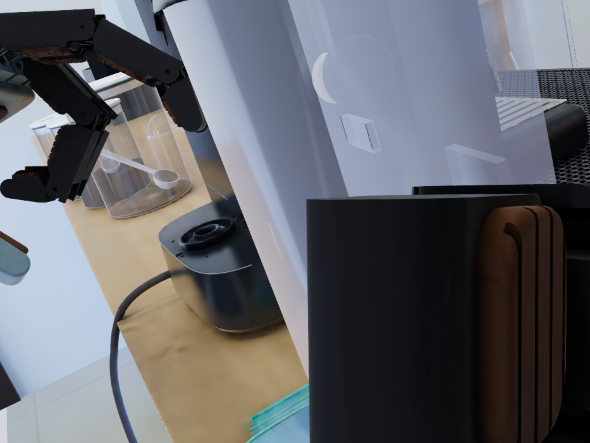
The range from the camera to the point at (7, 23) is 33.1 cm.
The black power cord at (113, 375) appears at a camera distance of 55.9 cm.
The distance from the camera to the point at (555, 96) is 72.4 cm.
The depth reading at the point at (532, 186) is 6.3 cm.
